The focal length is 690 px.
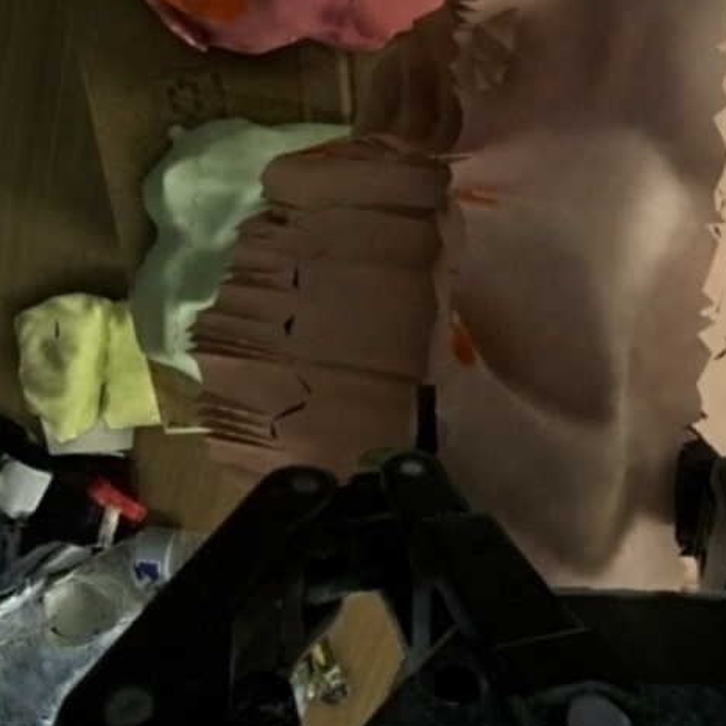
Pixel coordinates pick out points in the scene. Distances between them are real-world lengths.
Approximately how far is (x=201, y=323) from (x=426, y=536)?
0.453ft

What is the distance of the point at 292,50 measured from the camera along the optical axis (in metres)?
0.416

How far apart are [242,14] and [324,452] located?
251mm

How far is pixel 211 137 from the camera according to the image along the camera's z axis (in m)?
0.415

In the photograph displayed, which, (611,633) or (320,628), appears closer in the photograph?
(611,633)

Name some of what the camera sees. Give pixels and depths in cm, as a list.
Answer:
- red clip (120, 500): 83.2 cm
- crumpled bag (28, 614): 84.2 cm

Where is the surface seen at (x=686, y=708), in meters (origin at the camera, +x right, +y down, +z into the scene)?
(0.037, 0.039, 0.079)

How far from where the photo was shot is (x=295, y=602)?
11.1cm

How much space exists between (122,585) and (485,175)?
78.4 centimetres

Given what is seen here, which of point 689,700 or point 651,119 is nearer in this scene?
point 689,700

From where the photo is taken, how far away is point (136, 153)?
1.462ft

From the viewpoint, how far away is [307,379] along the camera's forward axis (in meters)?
0.210

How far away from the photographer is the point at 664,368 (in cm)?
13.5

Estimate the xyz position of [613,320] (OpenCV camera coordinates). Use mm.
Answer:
(40, -7, 108)

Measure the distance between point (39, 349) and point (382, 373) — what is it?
0.670 metres

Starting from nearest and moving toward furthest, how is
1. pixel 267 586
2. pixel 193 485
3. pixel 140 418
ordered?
pixel 267 586
pixel 140 418
pixel 193 485

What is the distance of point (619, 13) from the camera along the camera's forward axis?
5.79 inches

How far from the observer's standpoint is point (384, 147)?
6.92 inches
